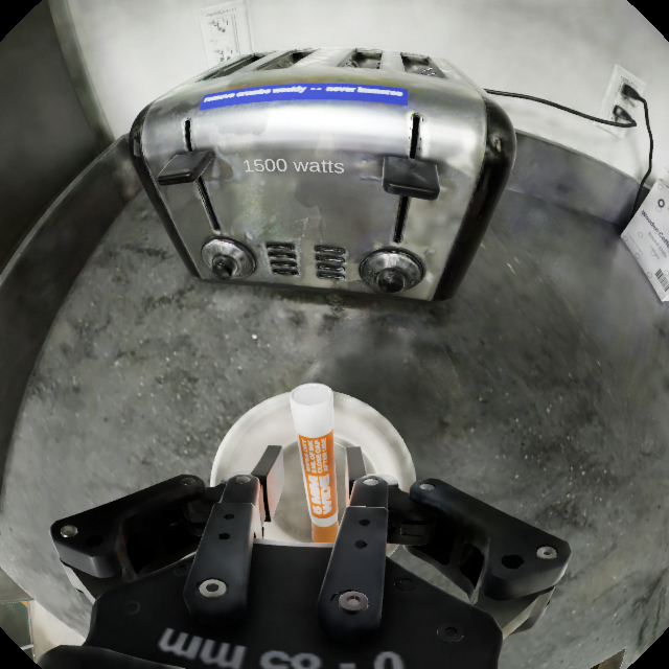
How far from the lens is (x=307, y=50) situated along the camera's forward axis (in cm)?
22.7

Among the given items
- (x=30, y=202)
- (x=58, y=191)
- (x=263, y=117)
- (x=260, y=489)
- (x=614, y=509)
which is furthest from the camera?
(x=58, y=191)

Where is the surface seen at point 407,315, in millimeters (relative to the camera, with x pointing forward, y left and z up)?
(273, -66, 18)

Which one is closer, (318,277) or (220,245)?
(220,245)

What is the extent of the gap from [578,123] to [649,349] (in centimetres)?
33.4

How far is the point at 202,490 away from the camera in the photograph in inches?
3.46

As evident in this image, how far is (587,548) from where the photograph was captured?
153 millimetres

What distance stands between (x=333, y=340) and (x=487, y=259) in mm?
201

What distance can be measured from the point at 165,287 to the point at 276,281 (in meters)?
0.133

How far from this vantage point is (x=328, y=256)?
0.234 m

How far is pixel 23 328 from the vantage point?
0.229 m

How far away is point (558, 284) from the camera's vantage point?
0.293 meters

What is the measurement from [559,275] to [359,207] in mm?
284

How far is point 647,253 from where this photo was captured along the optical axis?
0.300 meters

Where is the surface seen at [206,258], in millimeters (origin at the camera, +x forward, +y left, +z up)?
(244, 111, 66)

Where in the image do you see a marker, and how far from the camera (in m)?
[312,450], 0.131 m

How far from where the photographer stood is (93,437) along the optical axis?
0.212 meters

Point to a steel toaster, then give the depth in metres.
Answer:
(392, 140), 0.144 metres

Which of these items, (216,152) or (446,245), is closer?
(216,152)
